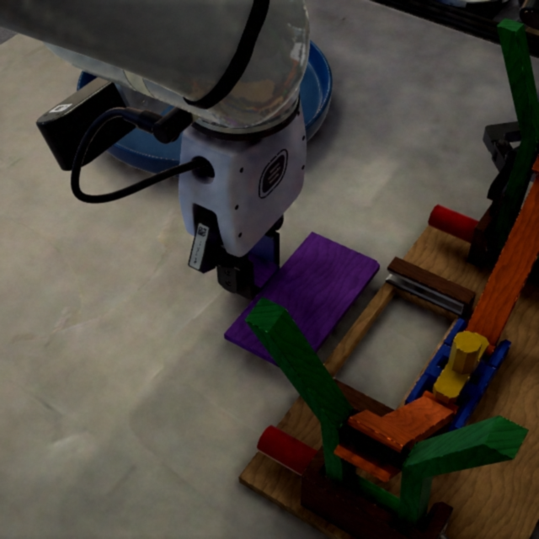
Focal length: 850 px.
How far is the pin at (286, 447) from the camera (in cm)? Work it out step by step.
True span ≈ 1.9 cm
Endpoints: (278, 462), (292, 437)
Span in pixels = √((292 - 278)² + (462 - 437)²) = 29 px
Depth = focal length · true span / span in pixels = 850 · 1.9 / 29 = 55.7 cm
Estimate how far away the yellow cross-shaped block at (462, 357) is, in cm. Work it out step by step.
True span ≈ 5.3 cm
Endpoints: (438, 399), (477, 333)
Span in pixels = √((477 - 438)² + (399 - 333)²) = 77 px
Depth = focal length · true span / span in pixels = 850 · 5.3 / 77 = 58.5 cm
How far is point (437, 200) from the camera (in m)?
0.760
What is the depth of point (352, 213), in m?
0.751
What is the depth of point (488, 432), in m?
0.371
